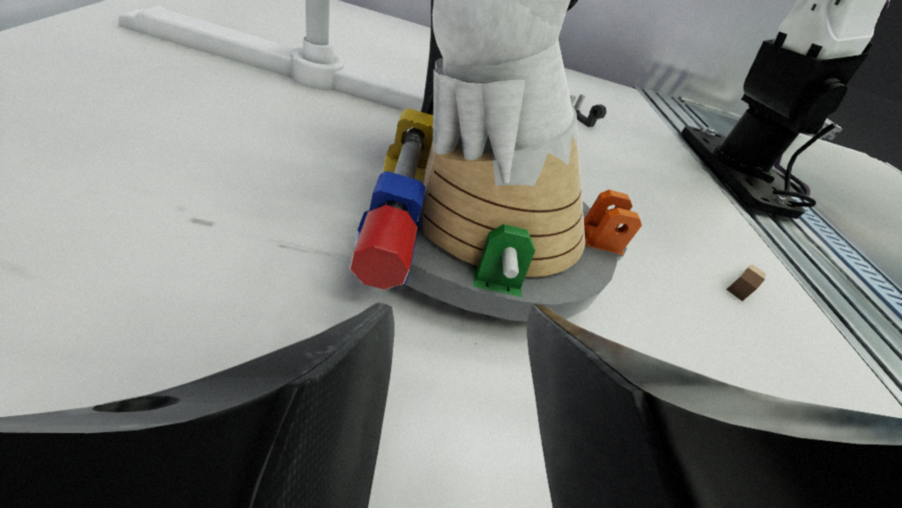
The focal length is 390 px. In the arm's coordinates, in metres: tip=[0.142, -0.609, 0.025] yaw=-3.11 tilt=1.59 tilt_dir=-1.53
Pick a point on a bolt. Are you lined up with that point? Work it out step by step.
Bolt: at (394, 245)
Going straight down, the gripper lands at: (400, 432)
Error right in the picture ≈ -0.018 m
Error up in the picture ≈ 0.048 m
Picture right, in the arm's axes = (cos(yaw), sin(yaw)) = (cos(-3.11), sin(-3.11)) = (-1.000, -0.032)
Picture up, in the arm's axes = (-sin(yaw), cos(yaw)) = (0.032, -1.000)
Move = error right × picture right + error up × picture up = -0.018 × (-1.000, -0.032) + 0.048 × (0.032, -1.000) = (0.020, -0.047) m
New position = tip + move = (0.142, -0.609) + (0.020, -0.047) = (0.162, -0.656) m
Length of the move = √(0.020² + (-0.047)²) = 0.051 m
Lined up (within 0.02 m)? 0.051 ≥ 0.02, so no
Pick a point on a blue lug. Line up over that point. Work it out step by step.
Blue lug: at (404, 195)
Going straight down, the gripper lands at: (400, 432)
Error right in the picture ≈ -0.016 m
Error up in the picture ≈ 0.084 m
Picture right, in the arm's axes = (cos(yaw), sin(yaw)) = (cos(-3.11), sin(-3.11)) = (-1.000, -0.032)
Picture up, in the arm's axes = (-sin(yaw), cos(yaw)) = (0.032, -1.000)
Move = error right × picture right + error up × picture up = -0.016 × (-1.000, -0.032) + 0.084 × (0.032, -1.000) = (0.019, -0.083) m
New position = tip + move = (0.142, -0.609) + (0.019, -0.083) = (0.161, -0.692) m
Length of the move = √(0.019² + (-0.083)²) = 0.085 m
Lined up before the move (within 0.02 m)? 0.085 ≥ 0.02, so no
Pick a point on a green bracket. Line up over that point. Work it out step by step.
Green bracket: at (504, 253)
Going straight down, the gripper lands at: (400, 432)
Error right in the picture ≈ 0.035 m
Error up in the picture ≈ 0.066 m
Picture right, in the arm's axes = (cos(yaw), sin(yaw)) = (cos(-3.11), sin(-3.11)) = (-1.000, -0.032)
Picture up, in the arm's axes = (-sin(yaw), cos(yaw)) = (0.032, -1.000)
Move = error right × picture right + error up × picture up = 0.035 × (-1.000, -0.032) + 0.066 × (0.032, -1.000) = (-0.033, -0.067) m
New position = tip + move = (0.142, -0.609) + (-0.033, -0.067) = (0.109, -0.676) m
Length of the move = √((-0.033)² + (-0.067)²) = 0.075 m
Lined up before the move (within 0.02 m)? 0.075 ≥ 0.02, so no
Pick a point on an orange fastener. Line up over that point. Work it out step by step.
Orange fastener: at (608, 239)
Going straight down, the gripper lands at: (400, 432)
Error right in the picture ≈ 0.112 m
Error up in the picture ≈ 0.110 m
Picture right, in the arm's axes = (cos(yaw), sin(yaw)) = (cos(-3.11), sin(-3.11)) = (-1.000, -0.032)
Picture up, in the arm's axes = (-sin(yaw), cos(yaw)) = (0.032, -1.000)
Move = error right × picture right + error up × picture up = 0.112 × (-1.000, -0.032) + 0.110 × (0.032, -1.000) = (-0.108, -0.114) m
New position = tip + move = (0.142, -0.609) + (-0.108, -0.114) = (0.034, -0.723) m
Length of the move = √((-0.108)² + (-0.114)²) = 0.157 m
Lined up before the move (within 0.02 m)? 0.157 ≥ 0.02, so no
